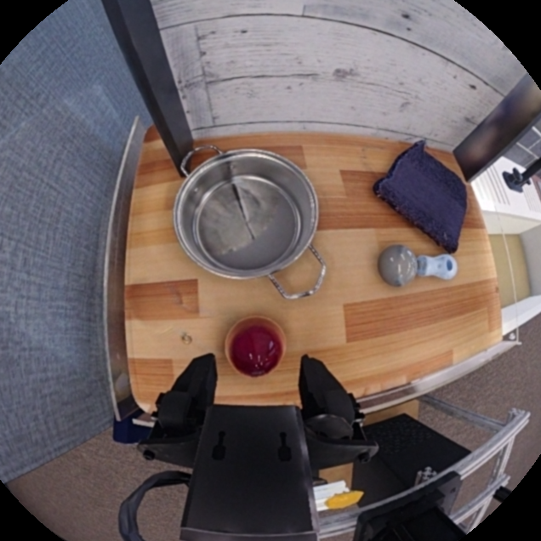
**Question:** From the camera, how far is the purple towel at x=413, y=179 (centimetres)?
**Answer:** It's 18.2 cm away.

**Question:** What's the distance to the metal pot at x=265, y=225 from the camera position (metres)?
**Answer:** Roughly 0.175 m.

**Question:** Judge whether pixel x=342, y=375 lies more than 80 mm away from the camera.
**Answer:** Yep

